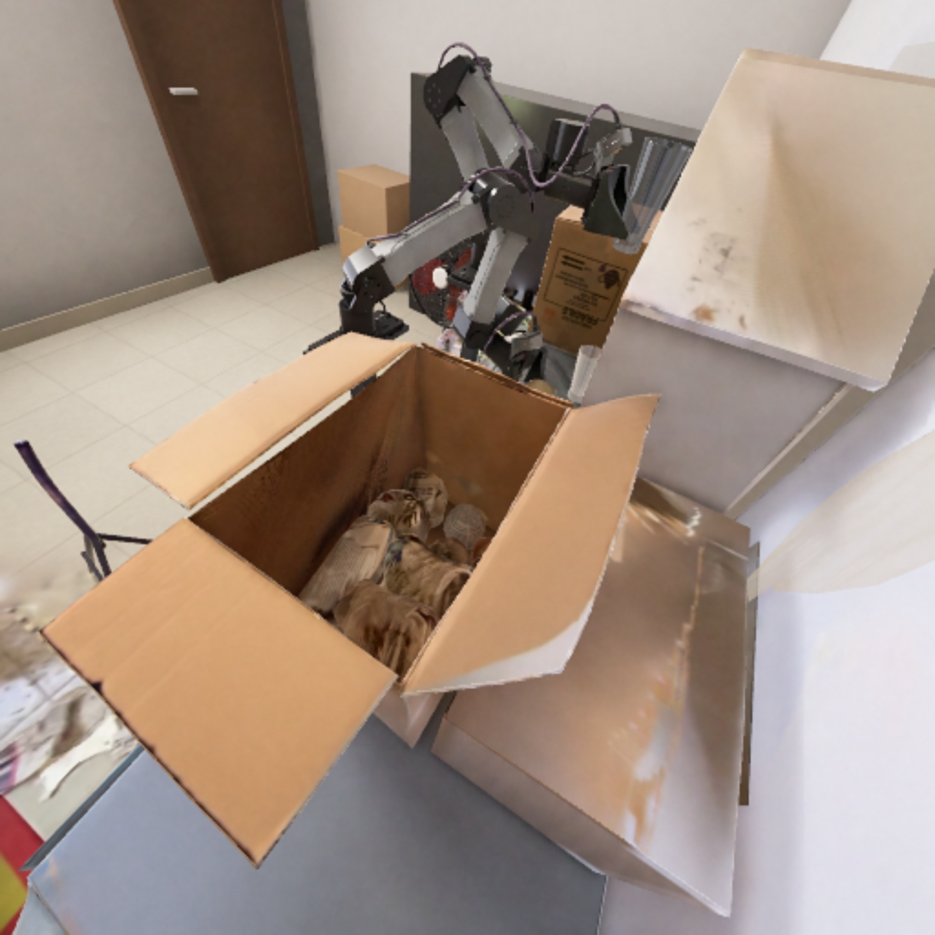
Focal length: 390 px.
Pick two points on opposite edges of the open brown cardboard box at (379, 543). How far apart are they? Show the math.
Physical span ≈ 47.5 cm
Endpoints: (115, 715), (592, 405)
Apparent span = √((592 - 115)² + (715 - 405)²) = 569 px
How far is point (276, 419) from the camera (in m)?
0.422
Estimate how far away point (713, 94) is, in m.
1.757
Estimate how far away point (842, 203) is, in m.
0.355
